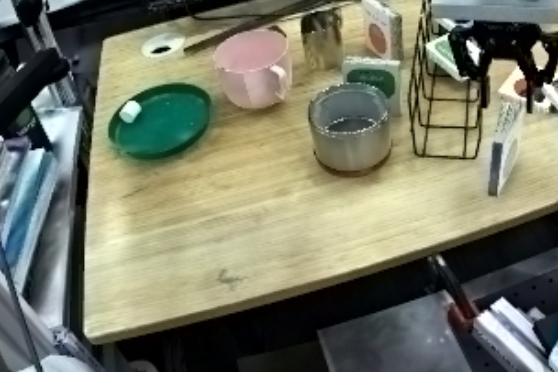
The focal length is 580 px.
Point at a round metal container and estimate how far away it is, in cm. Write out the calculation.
Pixel: (355, 112)
Endpoints: (347, 82), (353, 177)
Apparent span = √((353 − 347)² + (177 − 82)²) = 95 px
Physical span ≈ 14.2 cm
Distance from the camera = focal length × physical span / apparent span = 580 × 14.2 / 95 = 86.7 cm
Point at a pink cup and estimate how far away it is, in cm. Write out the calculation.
Pixel: (243, 81)
Endpoints: (218, 78), (290, 60)
Apparent span = √((290 − 218)² + (78 − 60)²) = 74 px
Physical span ≈ 12.1 cm
Distance from the camera = focal length × physical span / apparent span = 580 × 12.1 / 74 = 94.8 cm
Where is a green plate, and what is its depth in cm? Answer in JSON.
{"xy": [158, 136], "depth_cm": 91.5}
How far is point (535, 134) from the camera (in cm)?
86.4
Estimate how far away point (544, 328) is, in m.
0.584
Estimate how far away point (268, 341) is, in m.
1.421
